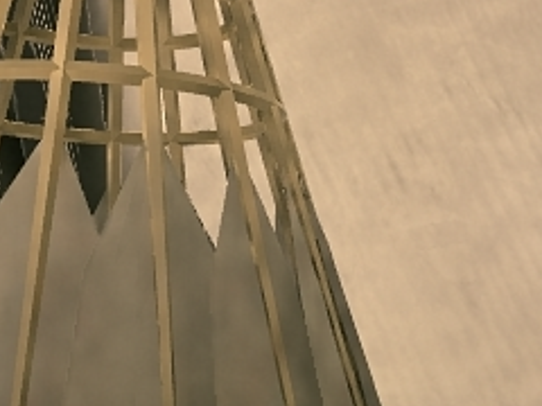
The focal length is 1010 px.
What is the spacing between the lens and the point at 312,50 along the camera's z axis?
29.0 centimetres

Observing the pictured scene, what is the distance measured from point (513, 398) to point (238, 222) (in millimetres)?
246

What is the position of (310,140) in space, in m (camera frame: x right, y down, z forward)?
(0.012, -0.018, 0.299)

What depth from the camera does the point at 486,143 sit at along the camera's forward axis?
280mm

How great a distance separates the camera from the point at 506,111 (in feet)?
0.903

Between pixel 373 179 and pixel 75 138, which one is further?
pixel 373 179

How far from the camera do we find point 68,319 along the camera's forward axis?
67mm

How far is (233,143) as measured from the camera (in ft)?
0.252

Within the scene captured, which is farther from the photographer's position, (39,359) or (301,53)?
(301,53)

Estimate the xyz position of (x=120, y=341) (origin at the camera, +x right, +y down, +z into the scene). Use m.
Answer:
(-0.010, 0.009, 0.066)

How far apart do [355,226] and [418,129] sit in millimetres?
36

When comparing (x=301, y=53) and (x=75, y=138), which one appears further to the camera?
(x=301, y=53)

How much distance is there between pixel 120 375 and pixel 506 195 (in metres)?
0.230

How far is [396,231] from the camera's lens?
0.979 feet

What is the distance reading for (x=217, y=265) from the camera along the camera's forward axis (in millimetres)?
71

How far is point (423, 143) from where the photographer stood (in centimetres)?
28.7

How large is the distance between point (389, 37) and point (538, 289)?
0.082 metres
